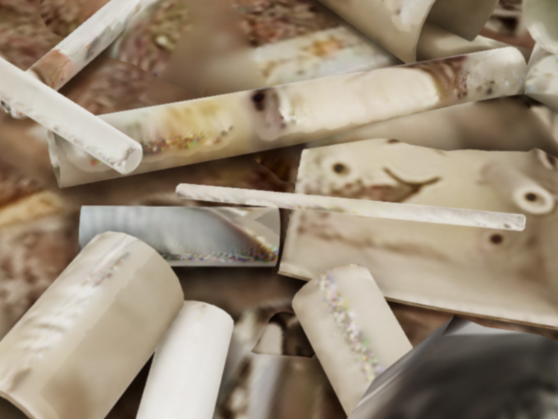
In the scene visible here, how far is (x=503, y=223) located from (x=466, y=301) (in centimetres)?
3.9

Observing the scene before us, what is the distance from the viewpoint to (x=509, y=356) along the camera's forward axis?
15.7cm

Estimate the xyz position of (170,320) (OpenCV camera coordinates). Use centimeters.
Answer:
(-2.8, 2.9, 24.9)

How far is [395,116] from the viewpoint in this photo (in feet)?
1.059

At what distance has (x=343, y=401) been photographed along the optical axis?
9.73 inches

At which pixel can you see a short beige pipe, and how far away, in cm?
(33, 375), 21.9 cm

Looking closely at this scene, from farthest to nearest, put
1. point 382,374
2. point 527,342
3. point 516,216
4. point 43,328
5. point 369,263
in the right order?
point 369,263
point 516,216
point 43,328
point 382,374
point 527,342

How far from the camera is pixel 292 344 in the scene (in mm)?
269

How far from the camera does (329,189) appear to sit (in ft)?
0.985

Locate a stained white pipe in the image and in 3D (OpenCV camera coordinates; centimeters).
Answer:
[450,85], at (5.7, -4.1, 32.6)

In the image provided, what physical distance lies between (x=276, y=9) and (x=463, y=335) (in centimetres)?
20.8

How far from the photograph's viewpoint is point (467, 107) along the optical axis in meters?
0.330

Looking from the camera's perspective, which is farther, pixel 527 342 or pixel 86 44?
pixel 86 44

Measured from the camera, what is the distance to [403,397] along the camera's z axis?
0.547 feet

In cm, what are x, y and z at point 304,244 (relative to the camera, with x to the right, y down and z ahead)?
(0.8, 1.0, 28.5)

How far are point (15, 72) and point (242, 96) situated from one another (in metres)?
0.071

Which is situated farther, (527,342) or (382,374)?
(382,374)

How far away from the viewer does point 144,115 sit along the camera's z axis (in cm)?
29.4

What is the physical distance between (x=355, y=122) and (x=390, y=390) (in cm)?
15.1
